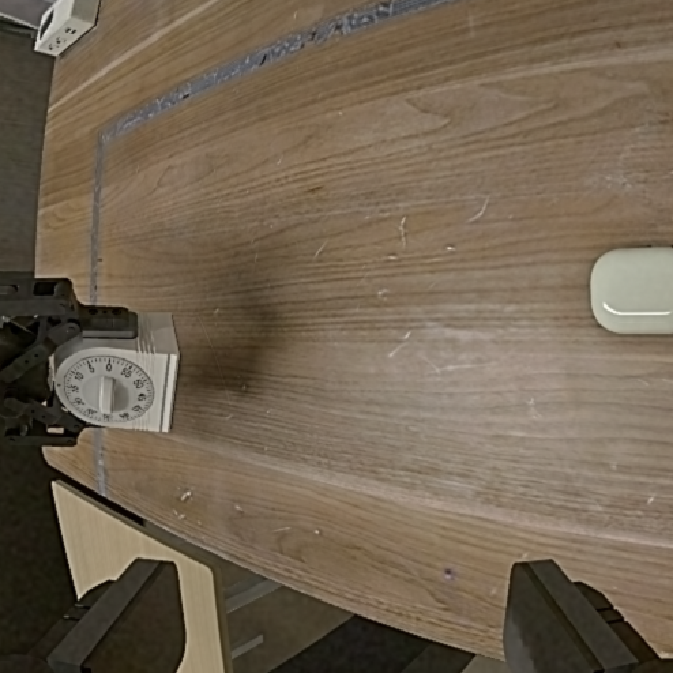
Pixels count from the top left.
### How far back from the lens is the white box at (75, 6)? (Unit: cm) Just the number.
61.0

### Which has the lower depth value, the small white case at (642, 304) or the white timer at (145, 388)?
small white case

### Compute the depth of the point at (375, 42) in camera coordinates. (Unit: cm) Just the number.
36.2

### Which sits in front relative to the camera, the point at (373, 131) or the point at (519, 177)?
point at (519, 177)

